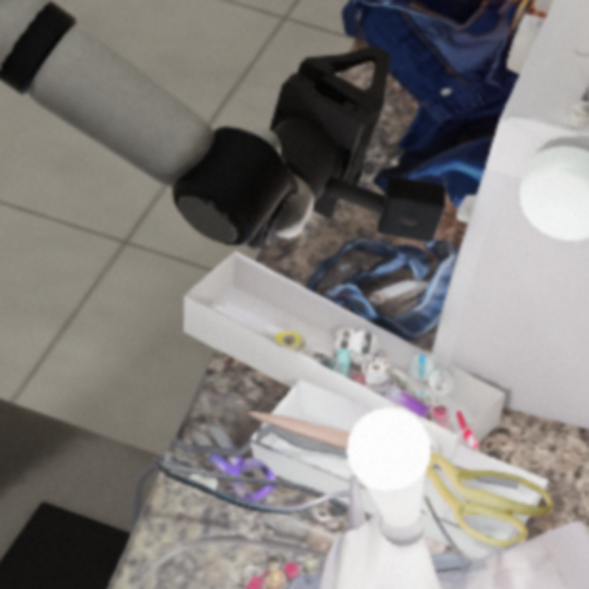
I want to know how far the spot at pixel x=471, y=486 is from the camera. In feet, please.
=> approx. 8.6ft
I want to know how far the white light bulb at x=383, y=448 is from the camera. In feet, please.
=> approx. 7.8ft
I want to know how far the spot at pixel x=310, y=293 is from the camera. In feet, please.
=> approx. 8.9ft
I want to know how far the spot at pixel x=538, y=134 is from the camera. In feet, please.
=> approx. 8.2ft
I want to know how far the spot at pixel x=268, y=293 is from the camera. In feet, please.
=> approx. 9.0ft
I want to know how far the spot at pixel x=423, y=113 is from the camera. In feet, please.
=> approx. 9.6ft
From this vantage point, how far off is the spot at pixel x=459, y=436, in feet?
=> approx. 8.5ft
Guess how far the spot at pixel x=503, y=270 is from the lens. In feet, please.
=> approx. 8.5ft
